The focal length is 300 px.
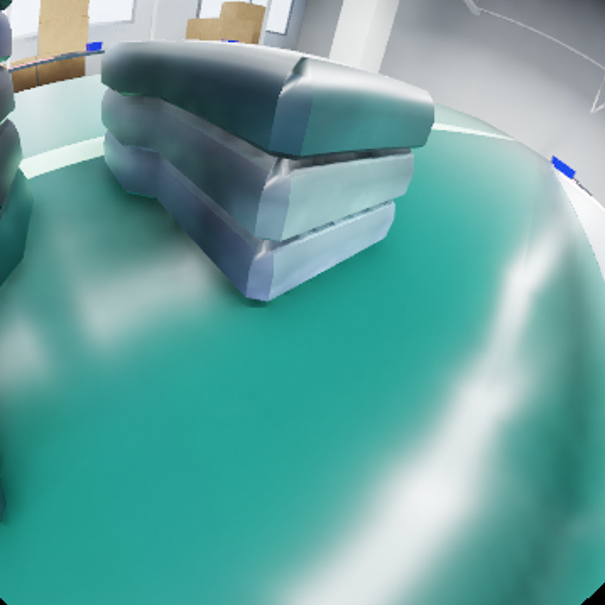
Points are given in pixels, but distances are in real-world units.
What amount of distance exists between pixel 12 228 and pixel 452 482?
15.9 cm

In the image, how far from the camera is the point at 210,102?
0.064 meters

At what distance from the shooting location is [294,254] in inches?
3.44

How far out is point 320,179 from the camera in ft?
0.235

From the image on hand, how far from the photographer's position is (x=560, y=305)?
0.144m

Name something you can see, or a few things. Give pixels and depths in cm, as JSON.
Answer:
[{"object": "shell", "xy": [252, 109], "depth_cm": 5.5}]

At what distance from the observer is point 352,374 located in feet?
0.279

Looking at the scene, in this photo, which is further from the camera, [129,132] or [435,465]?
[129,132]

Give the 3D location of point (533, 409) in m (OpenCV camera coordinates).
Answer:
(0.087, 0.043, 0.087)

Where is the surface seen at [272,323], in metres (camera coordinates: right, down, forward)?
(-0.009, 0.006, 0.091)

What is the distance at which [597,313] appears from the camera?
0.154 m

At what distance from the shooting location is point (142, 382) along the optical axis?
0.223 feet

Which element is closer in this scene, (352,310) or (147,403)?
(147,403)

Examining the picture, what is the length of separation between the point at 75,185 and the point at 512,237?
0.959ft

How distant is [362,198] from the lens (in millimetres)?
92

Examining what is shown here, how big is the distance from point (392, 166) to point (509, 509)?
0.392 ft
